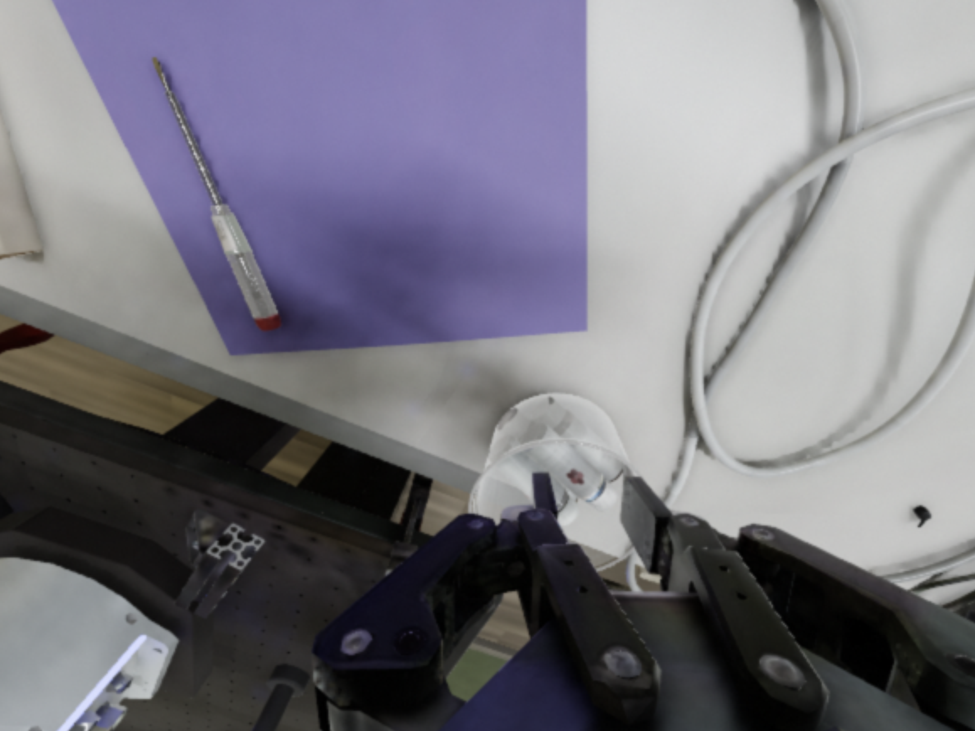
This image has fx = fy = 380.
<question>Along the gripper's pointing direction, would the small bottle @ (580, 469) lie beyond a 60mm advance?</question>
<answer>Yes</answer>
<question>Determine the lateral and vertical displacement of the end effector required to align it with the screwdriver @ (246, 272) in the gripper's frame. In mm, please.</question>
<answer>196mm left / 103mm up</answer>
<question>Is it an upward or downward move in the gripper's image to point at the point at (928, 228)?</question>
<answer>Up</answer>
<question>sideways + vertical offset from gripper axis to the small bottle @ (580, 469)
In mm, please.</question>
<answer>14mm right / 23mm down</answer>
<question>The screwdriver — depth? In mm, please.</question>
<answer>234mm</answer>
